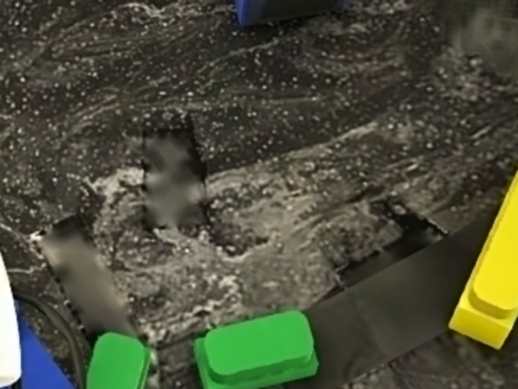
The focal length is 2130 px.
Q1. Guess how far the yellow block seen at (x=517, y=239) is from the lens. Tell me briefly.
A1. Around 1150 millimetres.

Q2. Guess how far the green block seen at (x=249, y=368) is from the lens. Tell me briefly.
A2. Around 1148 millimetres.

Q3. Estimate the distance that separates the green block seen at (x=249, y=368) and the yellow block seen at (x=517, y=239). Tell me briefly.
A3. Just about 161 millimetres.

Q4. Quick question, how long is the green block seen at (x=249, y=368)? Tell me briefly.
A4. Around 66 millimetres, longest side.

